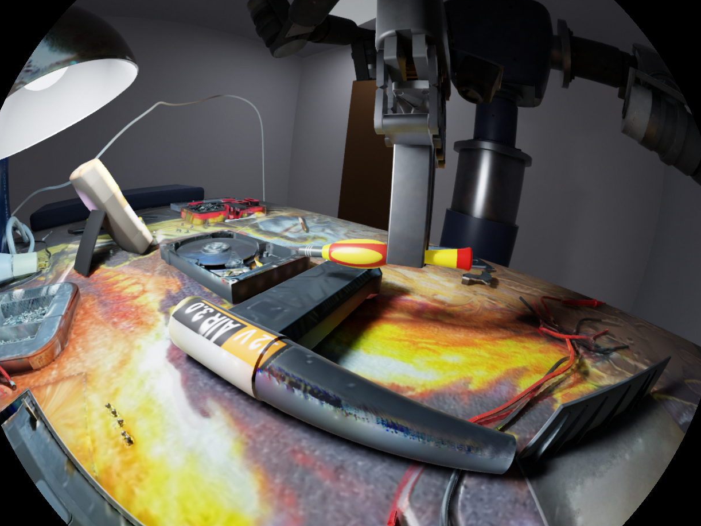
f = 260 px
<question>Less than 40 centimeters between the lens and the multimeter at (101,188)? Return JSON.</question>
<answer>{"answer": true}</answer>
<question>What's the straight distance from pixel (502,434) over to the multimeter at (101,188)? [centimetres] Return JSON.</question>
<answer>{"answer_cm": 35.2}</answer>
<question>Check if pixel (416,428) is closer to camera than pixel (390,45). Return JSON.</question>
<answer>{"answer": true}</answer>
